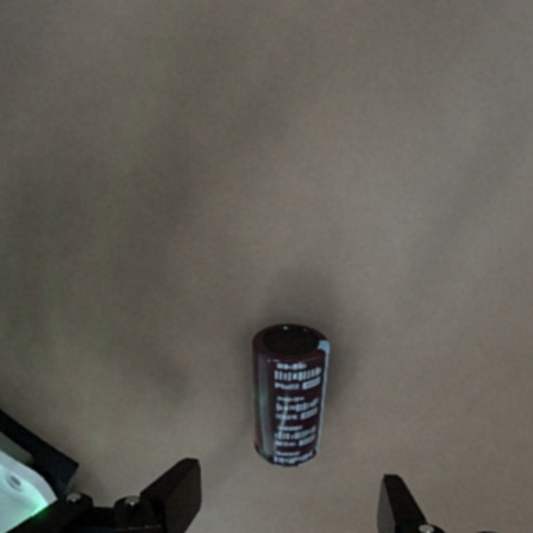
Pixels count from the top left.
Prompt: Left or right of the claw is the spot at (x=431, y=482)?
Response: right

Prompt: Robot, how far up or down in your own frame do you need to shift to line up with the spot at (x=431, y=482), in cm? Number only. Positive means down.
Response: +3.7

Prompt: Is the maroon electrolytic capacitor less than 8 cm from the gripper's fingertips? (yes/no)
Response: yes

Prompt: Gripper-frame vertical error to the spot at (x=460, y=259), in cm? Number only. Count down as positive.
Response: -9.4

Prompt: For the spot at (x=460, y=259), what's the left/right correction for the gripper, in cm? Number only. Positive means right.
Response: +7.3

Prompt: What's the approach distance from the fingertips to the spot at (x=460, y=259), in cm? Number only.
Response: 1.7

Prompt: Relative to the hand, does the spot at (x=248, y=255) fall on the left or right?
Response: left

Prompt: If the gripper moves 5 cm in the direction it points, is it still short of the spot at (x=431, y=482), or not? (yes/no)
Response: yes

